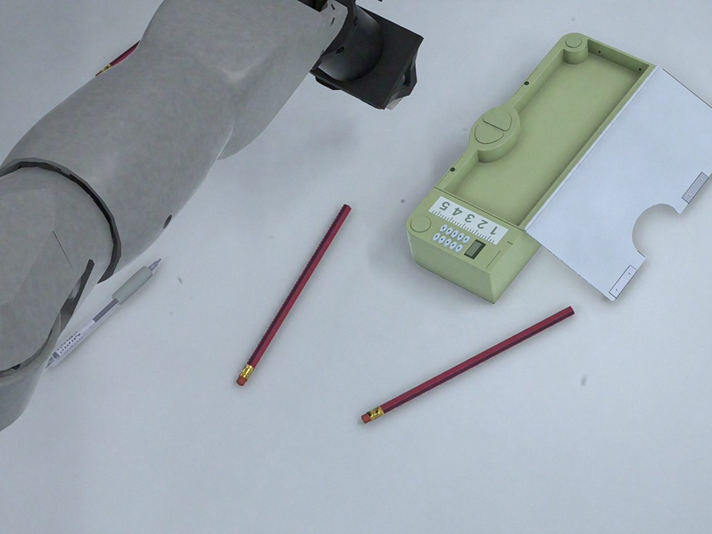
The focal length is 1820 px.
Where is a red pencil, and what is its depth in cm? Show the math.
Pixel: (532, 330)
Edge pixels: (362, 420), (572, 309)
Size in pixels = √((572 − 362)² + (420 − 309)²) = 238 px
True size ≈ 19.2 cm
Distance from the camera = focal length × true size / size in pixels = 1820 × 19.2 / 238 = 146.8 cm
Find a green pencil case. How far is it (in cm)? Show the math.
Pixel: (594, 183)
Edge pixels: (478, 118), (631, 236)
Size in pixels = √((631 − 478)² + (236 − 118)²) = 193 px
True size ≈ 16.7 cm
Distance from the camera = focal length × true size / size in pixels = 1820 × 16.7 / 193 = 157.5 cm
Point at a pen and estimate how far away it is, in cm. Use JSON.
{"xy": [87, 327], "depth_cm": 151.7}
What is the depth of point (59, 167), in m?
1.09
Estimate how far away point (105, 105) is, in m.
1.13
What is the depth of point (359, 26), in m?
1.40
